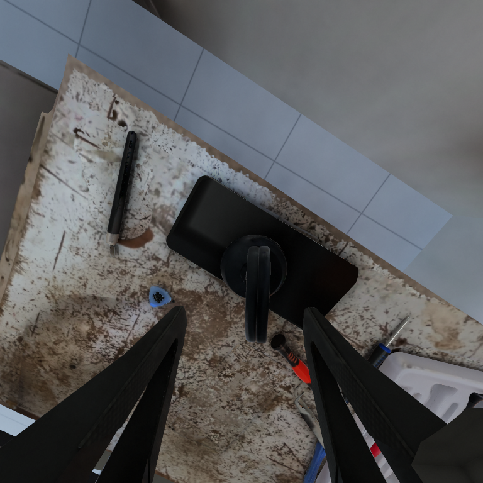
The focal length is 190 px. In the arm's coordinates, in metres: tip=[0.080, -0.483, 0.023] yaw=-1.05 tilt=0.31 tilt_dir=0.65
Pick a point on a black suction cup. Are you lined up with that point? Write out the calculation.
Black suction cup: at (251, 278)
Where the gripper would land: (246, 283)
Gap right in the image ≈ 0.003 m
Gap up in the image ≈ 0.020 m
Image right, in the arm's axes = (cos(yaw), sin(yaw)) = (cos(-1.05), sin(-1.05)) = (0.498, -0.867)
Image up, in the arm's axes = (-sin(yaw), cos(yaw)) = (0.867, 0.498)
Move = gap right · image right + gap up · image up = 0.003 · (0.498, -0.867) + 0.020 · (0.867, 0.498) = (0.019, 0.007) m
New position = tip + move = (0.080, -0.483) + (0.019, 0.007) = (0.099, -0.476) m
Distance to move = √(0.019² + 0.007²) = 0.02025 m
Lined up (within 0.02 m)? 0.02025 ≥ 0.02, so no
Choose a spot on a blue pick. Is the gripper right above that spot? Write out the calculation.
Blue pick: at (163, 292)
Where the gripper would land: (246, 283)
Gap right in the image ≈ -0.083 m
Gap up in the image ≈ -0.033 m
Image right, in the arm's axes = (cos(yaw), sin(yaw)) = (cos(-1.05), sin(-1.05)) = (0.498, -0.867)
Image up, in the arm's axes = (-sin(yaw), cos(yaw)) = (0.867, 0.498)
Move = gap right · image right + gap up · image up = -0.083 · (0.498, -0.867) + (-0.033) · (0.867, 0.498) = (-0.070, 0.056) m
New position = tip + move = (0.080, -0.483) + (-0.070, 0.056) = (0.010, -0.427) m
Distance to move = √((-0.070)² + 0.056²) = 0.090 m
Lined up (within 0.02 m)? 0.090 ≥ 0.02, so no
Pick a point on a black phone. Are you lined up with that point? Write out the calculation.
Black phone: at (210, 228)
Where the gripper would land: (246, 283)
Gap right in the image ≈ -0.031 m
Gap up in the image ≈ 0.034 m
Image right, in the arm's axes = (cos(yaw), sin(yaw)) = (cos(-1.05), sin(-1.05)) = (0.498, -0.867)
Image up, in the arm's axes = (-sin(yaw), cos(yaw)) = (0.867, 0.498)
Move = gap right · image right + gap up · image up = -0.031 · (0.498, -0.867) + 0.034 · (0.867, 0.498) = (0.014, 0.044) m
New position = tip + move = (0.080, -0.483) + (0.014, 0.044) = (0.094, -0.439) m
Distance to move = √(0.014² + 0.044²) = 0.046 m
Lined up (within 0.02 m)? 0.046 ≥ 0.02, so no
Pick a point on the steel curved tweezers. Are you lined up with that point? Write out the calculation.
Steel curved tweezers: at (316, 426)
Where the gripper would land: (246, 283)
Gap right in the image ≈ 0.081 m
Gap up in the image ≈ -0.187 m
Image right, in the arm's axes = (cos(yaw), sin(yaw)) = (cos(-1.05), sin(-1.05)) = (0.498, -0.867)
Image up, in the arm's axes = (-sin(yaw), cos(yaw)) = (0.867, 0.498)
Move = gap right · image right + gap up · image up = 0.081 · (0.498, -0.867) + (-0.187) · (0.867, 0.498) = (-0.122, -0.163) m
New position = tip + move = (0.080, -0.483) + (-0.122, -0.163) = (-0.042, -0.646) m
Distance to move = √((-0.122)² + (-0.163)²) = 0.204 m
Lined up (within 0.02 m)? 0.204 ≥ 0.02, so no
